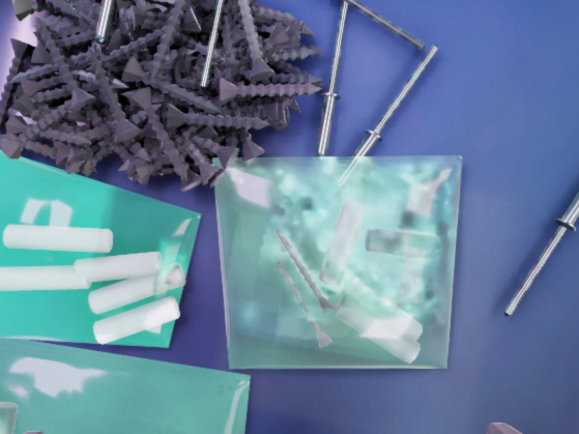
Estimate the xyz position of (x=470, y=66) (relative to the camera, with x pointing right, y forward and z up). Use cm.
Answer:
(5.2, 16.6, 4.3)

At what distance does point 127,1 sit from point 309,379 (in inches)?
4.57

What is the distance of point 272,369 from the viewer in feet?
0.536

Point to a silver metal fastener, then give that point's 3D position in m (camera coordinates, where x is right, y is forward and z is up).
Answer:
(328,111), at (0.011, 0.159, 0.029)

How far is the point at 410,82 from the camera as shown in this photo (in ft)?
0.527

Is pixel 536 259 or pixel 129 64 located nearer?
pixel 129 64

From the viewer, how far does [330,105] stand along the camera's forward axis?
160 mm

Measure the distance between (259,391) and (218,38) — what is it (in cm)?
9.9

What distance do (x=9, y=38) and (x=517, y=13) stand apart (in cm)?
14.5

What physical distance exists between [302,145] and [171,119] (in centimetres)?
3.9

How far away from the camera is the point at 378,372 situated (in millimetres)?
165

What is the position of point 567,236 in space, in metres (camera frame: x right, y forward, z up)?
(0.079, 0.167, -0.006)

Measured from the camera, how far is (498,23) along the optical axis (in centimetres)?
16.6

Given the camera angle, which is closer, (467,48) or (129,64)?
(129,64)

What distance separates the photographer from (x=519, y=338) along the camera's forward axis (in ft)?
0.546

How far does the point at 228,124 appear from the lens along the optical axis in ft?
0.489

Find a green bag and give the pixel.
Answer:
[310, 226]

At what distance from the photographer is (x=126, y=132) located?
0.145 meters
